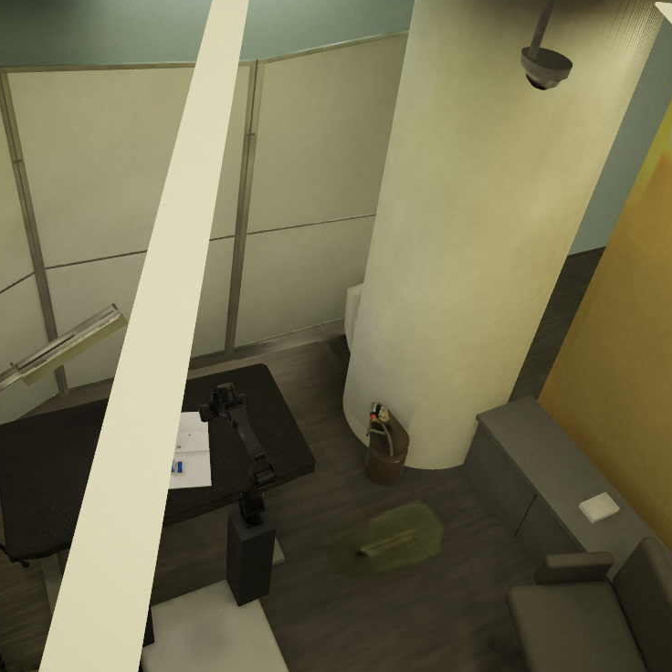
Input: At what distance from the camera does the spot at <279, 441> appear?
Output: 3.19 m.
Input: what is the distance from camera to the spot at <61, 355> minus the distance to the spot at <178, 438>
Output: -0.68 m.
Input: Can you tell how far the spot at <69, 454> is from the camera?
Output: 3.03 m.
